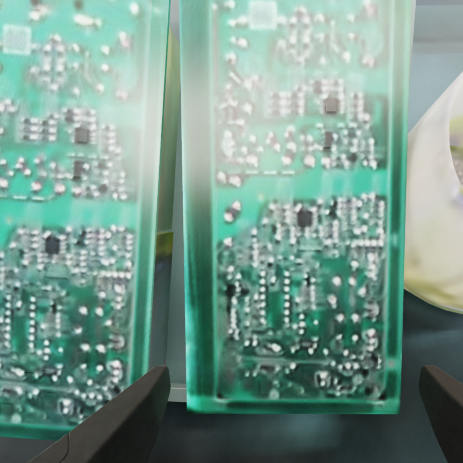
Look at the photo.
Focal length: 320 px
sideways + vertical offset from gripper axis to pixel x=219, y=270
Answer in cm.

2.8 centimeters left; 3.2 centimeters up.

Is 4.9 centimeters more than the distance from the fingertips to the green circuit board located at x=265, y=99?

No.

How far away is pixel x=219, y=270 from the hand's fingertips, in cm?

4.7 centimeters.

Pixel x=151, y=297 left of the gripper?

Yes.

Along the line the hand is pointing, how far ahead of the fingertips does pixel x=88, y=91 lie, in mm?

34 millimeters.

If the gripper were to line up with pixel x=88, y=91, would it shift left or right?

Left.

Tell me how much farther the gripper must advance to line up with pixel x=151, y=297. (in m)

0.017 meters.

